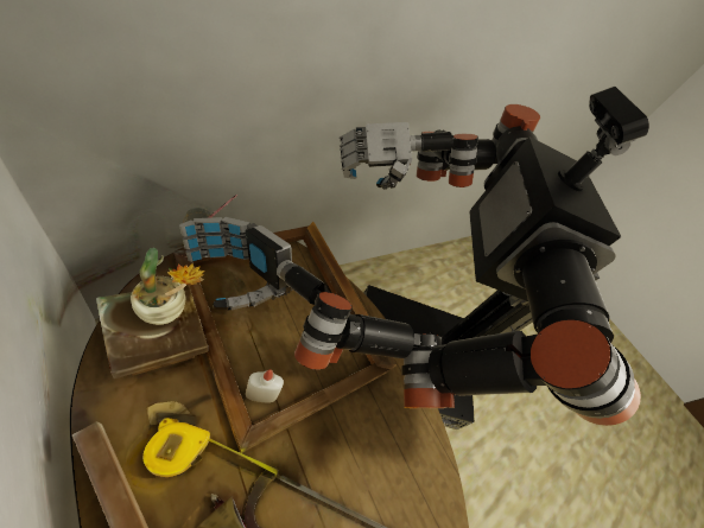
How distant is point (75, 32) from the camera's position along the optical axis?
695mm

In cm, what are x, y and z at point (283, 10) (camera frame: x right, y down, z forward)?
(-15.3, -59.4, 79.6)

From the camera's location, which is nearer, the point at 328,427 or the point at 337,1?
the point at 328,427

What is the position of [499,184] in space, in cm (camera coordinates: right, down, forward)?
(42.4, -22.7, 89.8)

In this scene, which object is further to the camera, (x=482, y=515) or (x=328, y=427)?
(x=482, y=515)

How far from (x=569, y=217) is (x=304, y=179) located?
0.950 metres

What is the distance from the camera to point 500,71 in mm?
1247

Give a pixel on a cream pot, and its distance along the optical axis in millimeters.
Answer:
(157,297), 675 millimeters

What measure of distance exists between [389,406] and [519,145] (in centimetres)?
79.9

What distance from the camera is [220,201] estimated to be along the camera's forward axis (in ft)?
4.052

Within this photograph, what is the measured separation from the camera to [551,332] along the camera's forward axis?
1.746 feet

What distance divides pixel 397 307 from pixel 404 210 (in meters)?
0.624

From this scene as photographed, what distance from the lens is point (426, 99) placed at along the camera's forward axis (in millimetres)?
1205

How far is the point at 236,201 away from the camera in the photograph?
1.269 metres

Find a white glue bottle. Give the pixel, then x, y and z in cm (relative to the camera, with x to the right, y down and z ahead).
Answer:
(264, 390), at (-17.7, 26.5, 70.1)

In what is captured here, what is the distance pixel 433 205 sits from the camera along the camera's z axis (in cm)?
200.2

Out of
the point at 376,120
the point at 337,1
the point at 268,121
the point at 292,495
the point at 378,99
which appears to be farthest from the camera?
the point at 376,120

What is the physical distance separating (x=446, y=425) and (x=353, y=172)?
45.06 inches

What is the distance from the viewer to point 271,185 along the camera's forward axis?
1.271 metres
